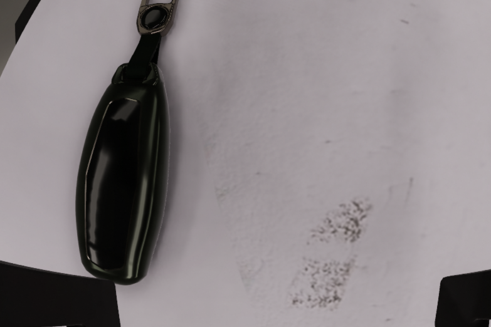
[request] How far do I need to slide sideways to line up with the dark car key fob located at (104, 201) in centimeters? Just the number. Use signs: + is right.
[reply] -6.8
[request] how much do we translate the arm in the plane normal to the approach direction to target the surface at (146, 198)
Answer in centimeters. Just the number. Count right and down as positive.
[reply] (-5.0, -2.1)
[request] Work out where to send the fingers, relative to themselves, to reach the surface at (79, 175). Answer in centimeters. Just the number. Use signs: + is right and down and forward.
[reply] (-8.2, -2.8, 5.2)
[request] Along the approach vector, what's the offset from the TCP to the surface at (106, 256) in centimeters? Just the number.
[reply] 4.6
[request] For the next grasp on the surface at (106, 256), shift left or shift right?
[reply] left
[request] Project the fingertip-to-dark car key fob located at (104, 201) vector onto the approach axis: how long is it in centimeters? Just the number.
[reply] 4.8
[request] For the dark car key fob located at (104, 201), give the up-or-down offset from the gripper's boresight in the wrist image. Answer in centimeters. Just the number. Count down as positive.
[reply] -1.9
